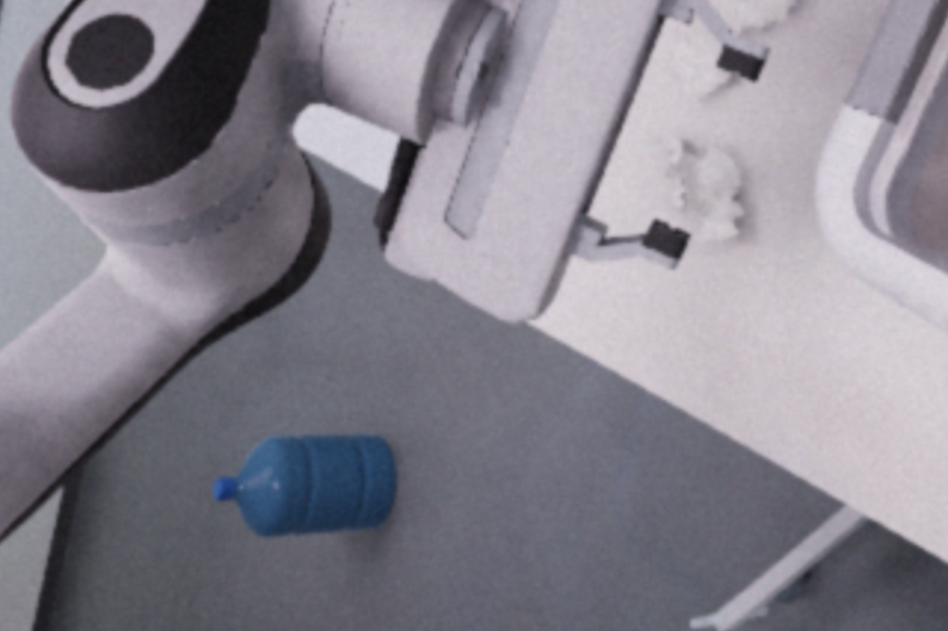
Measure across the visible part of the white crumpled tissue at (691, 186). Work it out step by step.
Actual span ≈ 7.3 cm
Opposite edges: (664, 193), (737, 177)
Apparent span = √((737 - 664)² + (193 - 177)²) = 75 px
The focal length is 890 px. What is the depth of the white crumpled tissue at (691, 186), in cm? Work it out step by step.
Depth = focal length · actual span / apparent span = 890 · 7.3 / 75 = 86.6 cm
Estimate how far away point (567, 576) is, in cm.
199.2
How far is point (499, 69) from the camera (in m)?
0.38
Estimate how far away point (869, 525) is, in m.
1.45
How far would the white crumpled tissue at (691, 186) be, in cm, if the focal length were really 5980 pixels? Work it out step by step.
Depth = focal length · actual span / apparent span = 5980 · 7.3 / 75 = 582.1 cm
